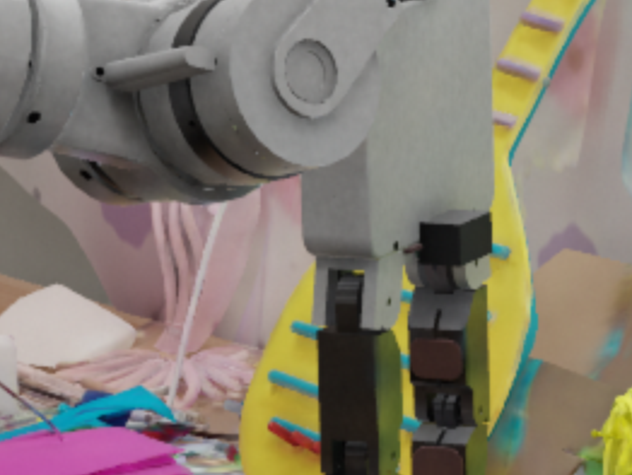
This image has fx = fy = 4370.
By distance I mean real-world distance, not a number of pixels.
(1) Distance of pixel (457, 452) relative to pixel (259, 169)?
Solution: About 0.44 m.
(2) Distance of pixel (281, 100) relative to pixel (447, 145)?
Solution: About 0.38 m.
(3) Distance of pixel (71, 464) relative to pixel (606, 268)?
Solution: About 0.34 m.
(4) Please tell me the depth of pixel (281, 100) as seen from the camera.
Solution: Its depth is about 1.92 m.
(5) is pixel (259, 169) behind pixel (447, 145) depth-wise
Yes or no?
Solution: No.
